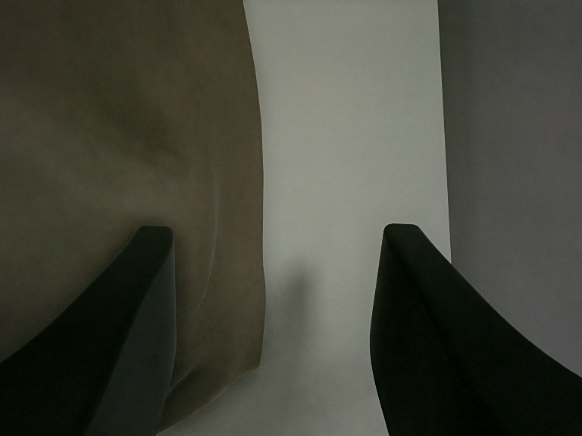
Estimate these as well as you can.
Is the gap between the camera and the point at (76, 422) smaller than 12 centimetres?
yep

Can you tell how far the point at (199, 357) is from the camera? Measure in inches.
5.5 inches from the camera.

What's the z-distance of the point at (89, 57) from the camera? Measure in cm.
About 11.1 centimetres.

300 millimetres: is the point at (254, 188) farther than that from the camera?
nope

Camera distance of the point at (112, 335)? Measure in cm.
Approximately 8.5 centimetres.

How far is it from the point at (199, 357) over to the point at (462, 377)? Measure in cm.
~7.1 centimetres

